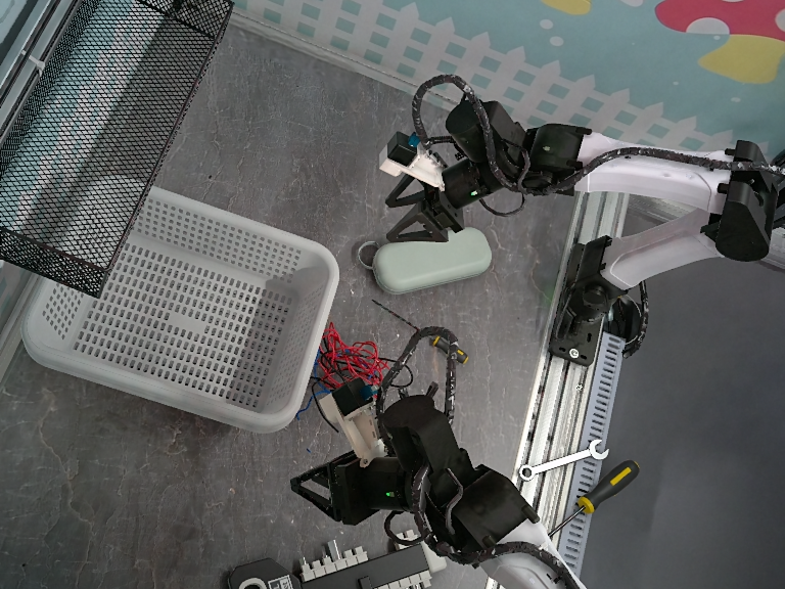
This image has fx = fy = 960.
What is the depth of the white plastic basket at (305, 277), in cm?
130.9
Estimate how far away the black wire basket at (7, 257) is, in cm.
90.5
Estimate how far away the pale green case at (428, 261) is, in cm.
150.9
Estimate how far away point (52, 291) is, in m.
1.204
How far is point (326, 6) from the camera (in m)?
1.543
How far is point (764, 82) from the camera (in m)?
1.424
